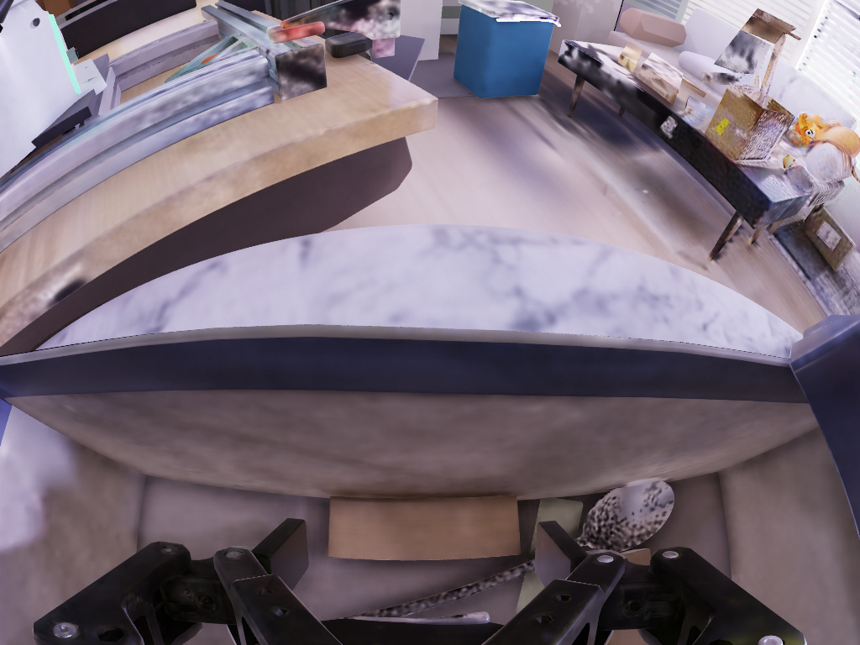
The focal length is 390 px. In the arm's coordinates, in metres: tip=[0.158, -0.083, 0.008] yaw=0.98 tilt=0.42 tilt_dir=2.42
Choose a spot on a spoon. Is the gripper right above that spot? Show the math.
Spoon: pixel (621, 516)
Spot straight below the gripper: (420, 537)
Gap right in the image ≈ 0.093 m
Gap up in the image ≈ 0.002 m
Image right, in the arm's axes = (cos(yaw), sin(yaw)) = (cos(0.98), sin(0.98)) = (0.557, 0.830)
Image up, in the arm's axes = (-sin(yaw), cos(yaw)) = (-0.830, 0.557)
Move = gap right × image right + gap up × image up = 0.093 × (0.557, 0.830) + 0.002 × (-0.830, 0.557) = (0.050, 0.078) m
Target = tip + move = (0.158, -0.083) + (0.050, 0.078) = (0.208, -0.005) m
Distance to move = √(0.050² + 0.078²) = 0.093 m
Lined up (within 0.02 m)? 0.093 ≥ 0.02, so no
